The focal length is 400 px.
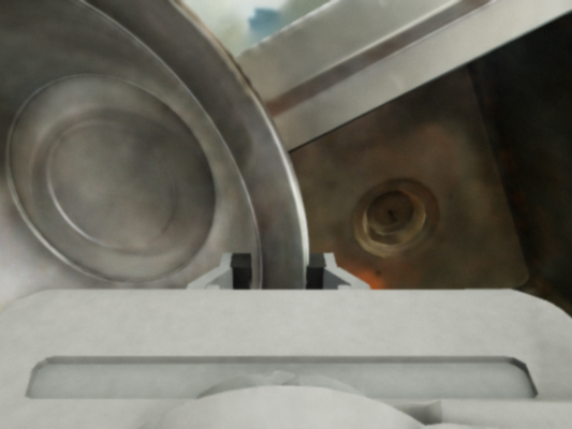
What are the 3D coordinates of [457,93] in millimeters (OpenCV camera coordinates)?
(199, -140, 470)

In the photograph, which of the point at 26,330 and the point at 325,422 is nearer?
the point at 325,422

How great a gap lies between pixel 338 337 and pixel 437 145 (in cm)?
42.3

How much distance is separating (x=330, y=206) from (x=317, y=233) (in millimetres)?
42

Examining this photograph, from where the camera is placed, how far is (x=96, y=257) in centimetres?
32.2

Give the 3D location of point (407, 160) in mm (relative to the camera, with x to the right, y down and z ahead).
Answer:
(151, -68, 503)

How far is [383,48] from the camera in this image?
0.894ft

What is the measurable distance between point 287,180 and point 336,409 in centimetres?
11.1

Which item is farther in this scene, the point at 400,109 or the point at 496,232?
the point at 496,232

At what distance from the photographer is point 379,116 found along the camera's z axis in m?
0.48

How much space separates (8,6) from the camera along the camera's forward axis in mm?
198

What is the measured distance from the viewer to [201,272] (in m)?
0.30

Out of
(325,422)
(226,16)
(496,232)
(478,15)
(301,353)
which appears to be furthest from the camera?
(226,16)

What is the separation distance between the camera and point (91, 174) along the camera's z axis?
291 mm

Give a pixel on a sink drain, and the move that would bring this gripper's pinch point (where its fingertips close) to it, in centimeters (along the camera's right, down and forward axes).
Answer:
[387,224], offset (14.9, -1.1, 36.4)

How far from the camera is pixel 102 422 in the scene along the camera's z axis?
97mm

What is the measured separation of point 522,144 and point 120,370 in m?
0.47

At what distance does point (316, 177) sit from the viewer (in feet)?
1.66
